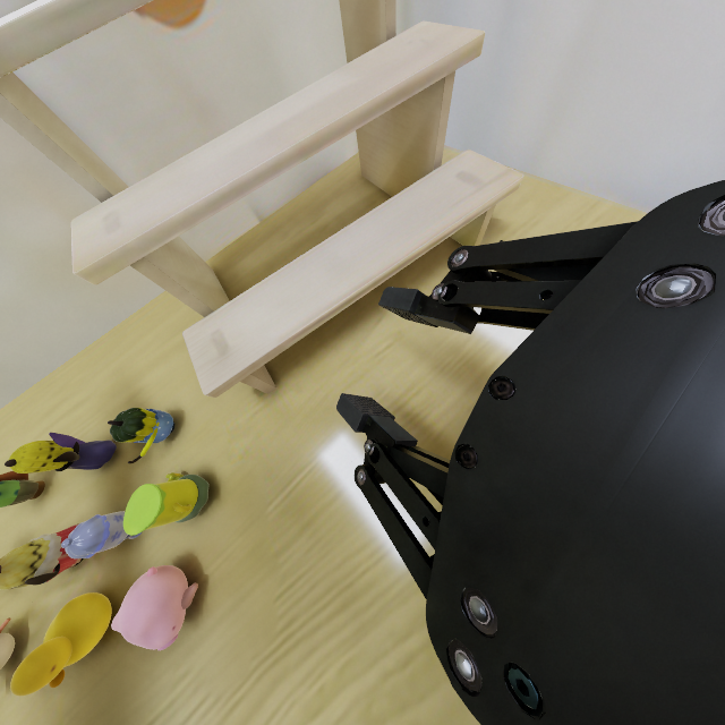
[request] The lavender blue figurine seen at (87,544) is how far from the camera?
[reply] Approx. 14.0 cm.
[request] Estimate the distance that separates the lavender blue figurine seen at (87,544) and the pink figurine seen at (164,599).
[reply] Approx. 6.5 cm.
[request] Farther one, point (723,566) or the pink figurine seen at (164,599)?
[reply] The pink figurine seen at (164,599).
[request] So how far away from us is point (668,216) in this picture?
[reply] Approx. 3.2 cm.
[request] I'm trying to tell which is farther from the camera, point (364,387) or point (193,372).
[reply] Point (193,372).
